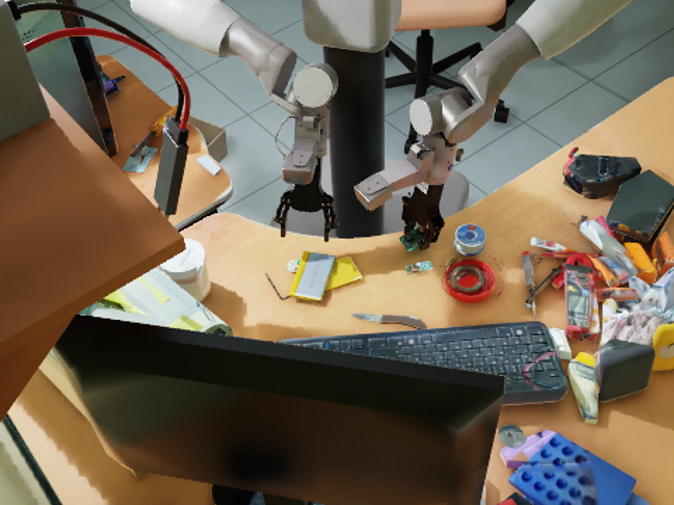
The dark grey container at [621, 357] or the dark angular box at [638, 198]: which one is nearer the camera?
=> the dark grey container
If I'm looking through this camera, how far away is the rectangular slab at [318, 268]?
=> about 1.5 metres
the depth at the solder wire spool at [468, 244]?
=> about 1.5 metres
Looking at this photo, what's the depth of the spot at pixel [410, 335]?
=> about 1.4 metres
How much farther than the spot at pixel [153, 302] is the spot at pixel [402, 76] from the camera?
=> about 1.6 metres
